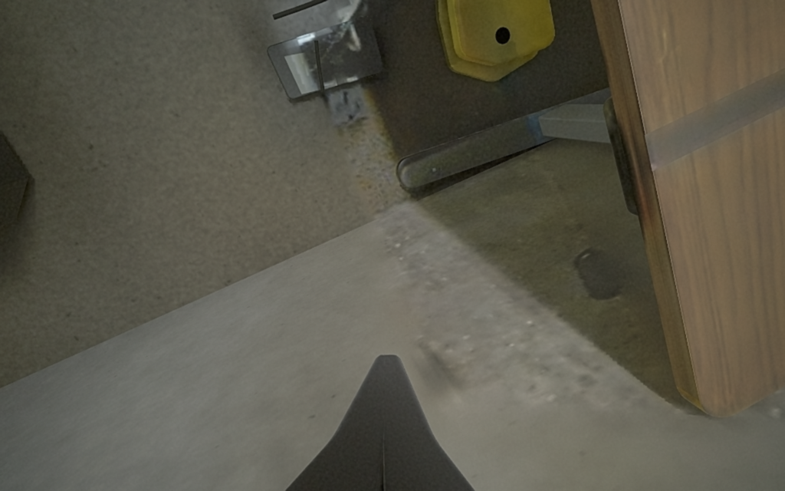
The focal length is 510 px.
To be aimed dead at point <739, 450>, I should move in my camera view down.
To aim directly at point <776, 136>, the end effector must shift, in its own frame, down.
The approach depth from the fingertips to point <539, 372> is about 29.1 cm.
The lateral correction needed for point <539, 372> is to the right.
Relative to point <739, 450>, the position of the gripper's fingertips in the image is higher.
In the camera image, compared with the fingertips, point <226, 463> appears lower.
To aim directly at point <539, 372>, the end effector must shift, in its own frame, down.
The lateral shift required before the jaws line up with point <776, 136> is 24.2 cm to the right.
